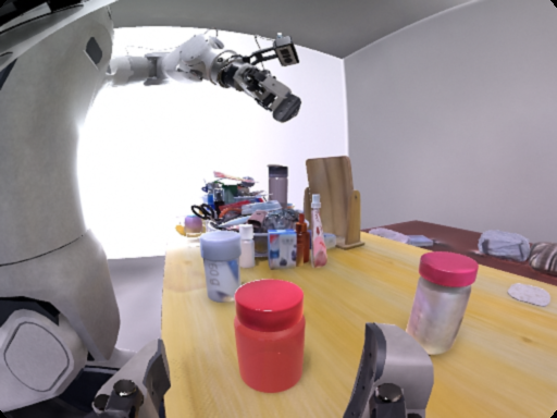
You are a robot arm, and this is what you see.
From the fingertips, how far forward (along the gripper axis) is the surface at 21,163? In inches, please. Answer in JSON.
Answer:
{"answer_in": 1.8}
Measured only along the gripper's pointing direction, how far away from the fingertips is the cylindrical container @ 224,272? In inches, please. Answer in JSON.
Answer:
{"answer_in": 8.1}
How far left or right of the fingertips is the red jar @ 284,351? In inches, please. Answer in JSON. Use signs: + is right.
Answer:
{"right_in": 0.5}
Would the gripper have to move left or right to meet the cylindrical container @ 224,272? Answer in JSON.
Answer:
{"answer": "left"}
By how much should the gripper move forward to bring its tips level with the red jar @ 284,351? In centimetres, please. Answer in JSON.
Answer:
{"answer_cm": 4.8}
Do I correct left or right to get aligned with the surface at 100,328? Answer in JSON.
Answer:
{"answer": "left"}
